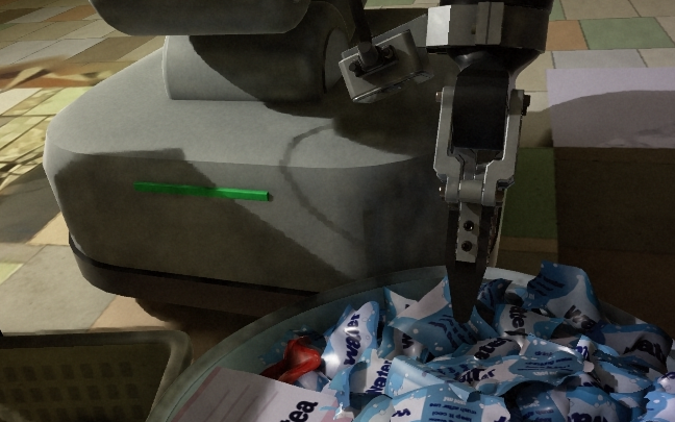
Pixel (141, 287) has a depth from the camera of 715 mm.
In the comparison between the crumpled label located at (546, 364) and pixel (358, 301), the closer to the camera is the crumpled label located at (546, 364).
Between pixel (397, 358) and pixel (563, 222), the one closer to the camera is pixel (397, 358).
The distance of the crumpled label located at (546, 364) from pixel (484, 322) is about 65 mm.
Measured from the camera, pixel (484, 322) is 474 mm away.
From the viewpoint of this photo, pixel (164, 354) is 537 mm away.
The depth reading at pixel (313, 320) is 563 mm.
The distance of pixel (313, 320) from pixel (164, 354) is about 141 mm.
